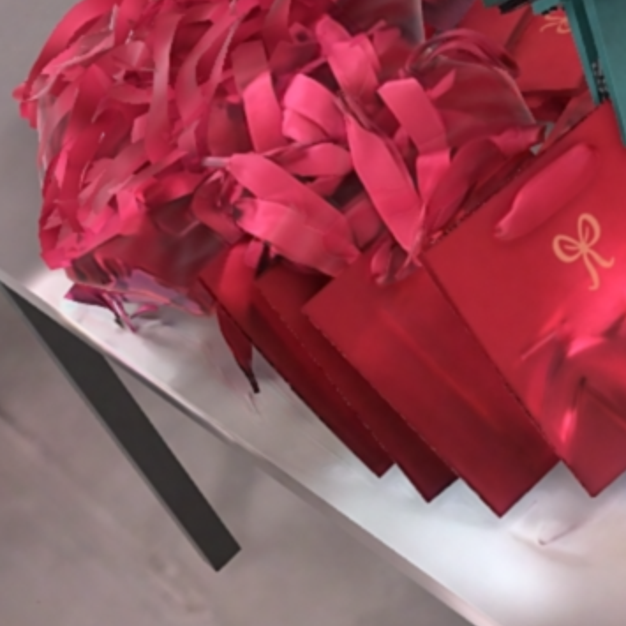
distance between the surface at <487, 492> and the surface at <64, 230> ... 35.2 centimeters
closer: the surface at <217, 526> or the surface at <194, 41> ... the surface at <194, 41>
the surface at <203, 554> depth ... 189.2 centimeters
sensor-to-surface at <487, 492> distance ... 75.1 centimeters
